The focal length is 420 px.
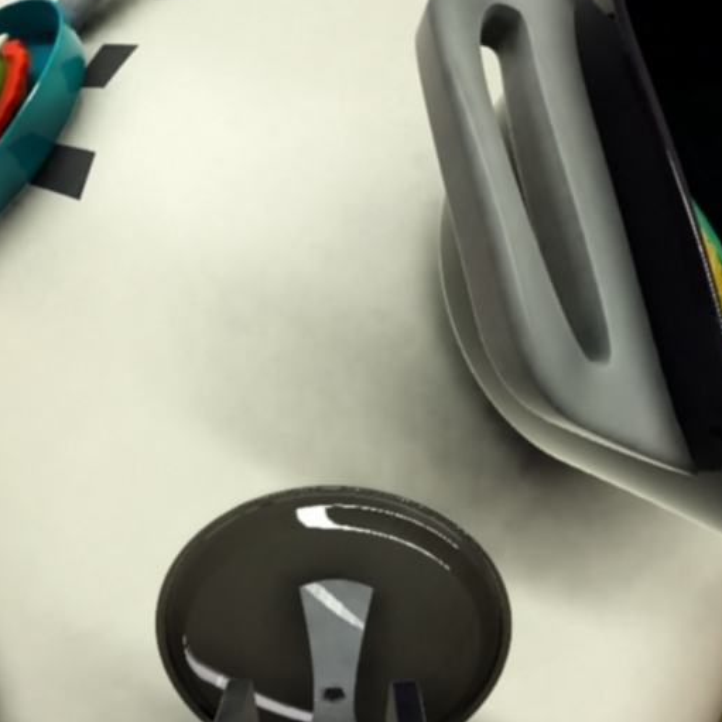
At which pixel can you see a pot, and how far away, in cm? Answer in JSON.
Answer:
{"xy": [605, 211], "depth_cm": 3.3}

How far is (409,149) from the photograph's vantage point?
11.7 centimetres

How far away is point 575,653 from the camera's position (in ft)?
0.37

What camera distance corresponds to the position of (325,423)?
11.1cm

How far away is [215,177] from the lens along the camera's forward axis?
11.3cm

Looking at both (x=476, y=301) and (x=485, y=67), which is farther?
(x=485, y=67)

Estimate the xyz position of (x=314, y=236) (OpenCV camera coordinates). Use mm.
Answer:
(-13, -35, 114)

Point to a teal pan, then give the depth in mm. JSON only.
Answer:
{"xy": [47, 95], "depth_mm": 92}

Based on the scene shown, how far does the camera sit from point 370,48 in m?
0.12

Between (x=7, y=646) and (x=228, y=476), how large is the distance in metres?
0.13

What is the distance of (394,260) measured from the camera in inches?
4.52

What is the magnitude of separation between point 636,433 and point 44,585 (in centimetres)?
16.8

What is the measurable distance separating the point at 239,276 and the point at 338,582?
87 mm

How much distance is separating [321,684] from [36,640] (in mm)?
117

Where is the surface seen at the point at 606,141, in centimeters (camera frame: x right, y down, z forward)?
(2.4, -2.2, 3.3)

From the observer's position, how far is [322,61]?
11.8cm

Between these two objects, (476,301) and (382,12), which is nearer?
(476,301)

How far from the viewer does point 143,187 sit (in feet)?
0.37

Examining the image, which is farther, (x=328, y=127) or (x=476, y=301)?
(x=328, y=127)
